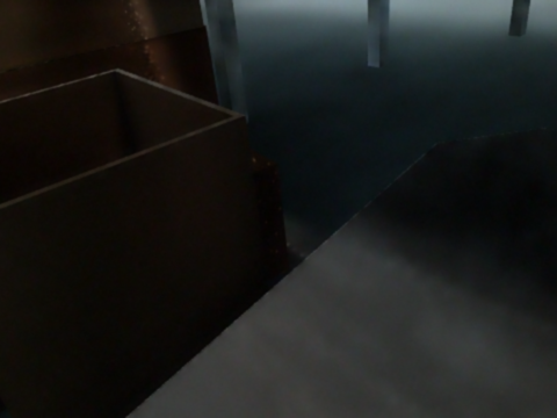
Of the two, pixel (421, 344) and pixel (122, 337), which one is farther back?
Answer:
Pixel (122, 337).
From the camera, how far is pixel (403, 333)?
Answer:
About 238 mm.
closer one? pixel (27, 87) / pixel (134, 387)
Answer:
pixel (134, 387)
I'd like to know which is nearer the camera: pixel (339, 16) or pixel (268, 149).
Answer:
Pixel (268, 149) is closest.
